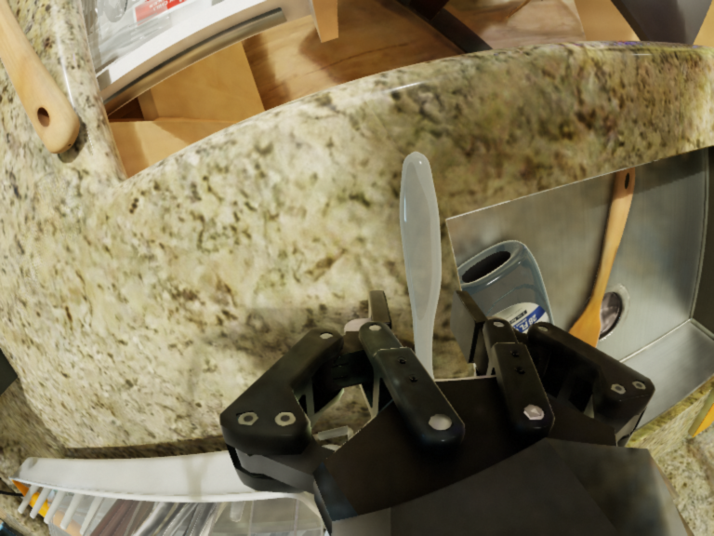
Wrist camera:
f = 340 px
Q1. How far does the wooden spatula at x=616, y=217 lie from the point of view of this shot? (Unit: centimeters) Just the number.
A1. 34.5

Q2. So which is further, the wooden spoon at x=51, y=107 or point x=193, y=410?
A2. point x=193, y=410

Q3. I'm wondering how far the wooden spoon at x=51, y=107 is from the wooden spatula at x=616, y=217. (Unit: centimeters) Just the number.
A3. 56.9

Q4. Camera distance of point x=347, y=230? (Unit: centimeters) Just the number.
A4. 19.3

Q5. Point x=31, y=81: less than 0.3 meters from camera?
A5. yep

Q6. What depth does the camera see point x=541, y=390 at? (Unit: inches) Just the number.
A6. 3.1

